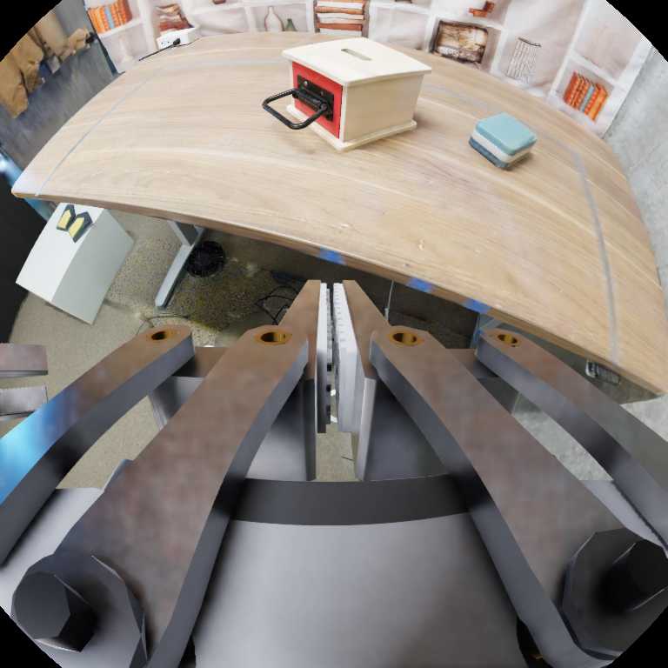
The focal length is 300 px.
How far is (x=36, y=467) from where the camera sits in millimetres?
16

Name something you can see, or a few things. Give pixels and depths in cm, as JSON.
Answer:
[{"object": "black round fan", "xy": [206, 263], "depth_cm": 117.9}, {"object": "small teal case", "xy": [491, 131], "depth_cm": 32.2}, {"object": "white power outlet box", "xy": [186, 34], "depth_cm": 48.9}, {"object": "wooden drawer", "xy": [316, 98], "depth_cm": 30.1}, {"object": "light wooden box", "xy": [386, 104], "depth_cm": 31.0}]

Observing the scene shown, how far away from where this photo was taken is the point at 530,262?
0.31m

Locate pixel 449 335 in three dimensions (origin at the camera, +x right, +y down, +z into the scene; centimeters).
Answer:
(49.2, 0.6, 120.2)

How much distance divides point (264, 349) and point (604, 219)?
2.091 feet

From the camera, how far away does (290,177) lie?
329mm

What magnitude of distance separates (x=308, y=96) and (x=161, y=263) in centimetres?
124.8

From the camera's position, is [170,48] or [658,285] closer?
[658,285]

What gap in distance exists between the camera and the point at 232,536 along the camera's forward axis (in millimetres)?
20

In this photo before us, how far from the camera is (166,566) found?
13mm

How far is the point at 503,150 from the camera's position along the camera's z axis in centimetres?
32.7

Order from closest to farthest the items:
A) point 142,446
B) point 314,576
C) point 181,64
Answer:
point 314,576 → point 181,64 → point 142,446

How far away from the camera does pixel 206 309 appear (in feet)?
3.92

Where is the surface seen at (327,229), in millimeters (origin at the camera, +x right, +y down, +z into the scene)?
(-7, -113, 307)

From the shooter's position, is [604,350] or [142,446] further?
[142,446]

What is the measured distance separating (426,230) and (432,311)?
0.97 meters

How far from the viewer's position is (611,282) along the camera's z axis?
0.31 metres
